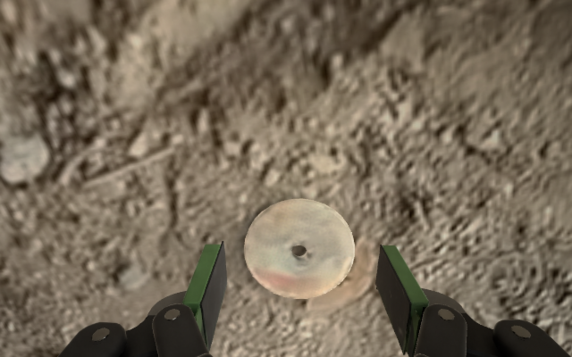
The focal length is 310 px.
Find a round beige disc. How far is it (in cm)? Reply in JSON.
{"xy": [265, 253], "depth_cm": 15.7}
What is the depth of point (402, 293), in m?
0.108
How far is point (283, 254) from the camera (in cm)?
15.7
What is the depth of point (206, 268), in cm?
11.8
